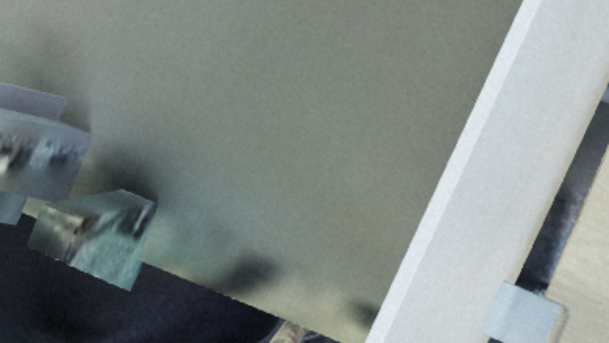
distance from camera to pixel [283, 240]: 1.40 m
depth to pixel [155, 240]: 1.44 m
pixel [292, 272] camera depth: 1.40 m
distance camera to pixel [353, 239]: 1.38 m
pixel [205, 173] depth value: 1.43 m
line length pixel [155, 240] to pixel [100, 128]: 0.14 m
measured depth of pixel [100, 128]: 1.47 m
